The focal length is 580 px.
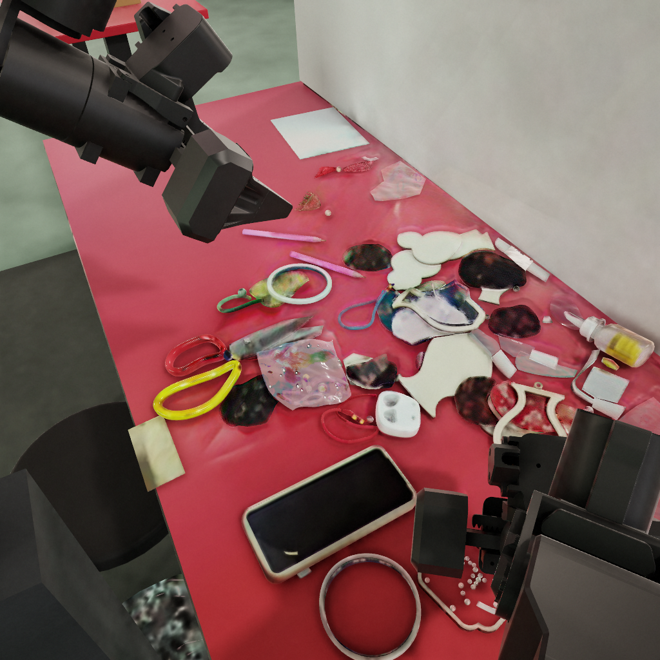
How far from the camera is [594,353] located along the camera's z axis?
2.303 ft

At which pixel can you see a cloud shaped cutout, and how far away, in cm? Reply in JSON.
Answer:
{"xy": [402, 271], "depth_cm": 84.8}

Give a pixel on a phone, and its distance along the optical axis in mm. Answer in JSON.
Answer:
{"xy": [350, 496], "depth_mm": 577}

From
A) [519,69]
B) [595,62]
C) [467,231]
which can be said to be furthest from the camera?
[467,231]

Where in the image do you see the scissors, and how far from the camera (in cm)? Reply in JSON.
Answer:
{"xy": [249, 349], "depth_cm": 73.7}

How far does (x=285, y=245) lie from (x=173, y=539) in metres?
0.493

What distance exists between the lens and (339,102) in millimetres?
1248

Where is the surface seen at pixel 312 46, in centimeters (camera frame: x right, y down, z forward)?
(-3.7, -62.1, 127.6)

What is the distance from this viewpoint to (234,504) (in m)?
0.589

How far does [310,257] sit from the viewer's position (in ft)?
2.868

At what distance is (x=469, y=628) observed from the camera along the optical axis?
0.491 metres

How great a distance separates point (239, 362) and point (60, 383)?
1204 mm

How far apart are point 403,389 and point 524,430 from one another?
0.143 m

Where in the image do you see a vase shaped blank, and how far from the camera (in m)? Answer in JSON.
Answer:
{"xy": [448, 352], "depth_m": 0.721}

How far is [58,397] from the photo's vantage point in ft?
5.460

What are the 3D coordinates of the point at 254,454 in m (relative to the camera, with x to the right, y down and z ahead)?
(-0.081, 0.135, 0.631)

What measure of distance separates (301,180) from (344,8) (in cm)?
34.7

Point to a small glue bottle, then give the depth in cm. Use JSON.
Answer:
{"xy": [642, 349], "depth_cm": 67.3}

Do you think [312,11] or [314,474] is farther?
[312,11]

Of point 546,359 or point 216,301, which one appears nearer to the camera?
point 546,359

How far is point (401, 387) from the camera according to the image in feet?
2.269

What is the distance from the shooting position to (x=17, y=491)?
61.3 cm
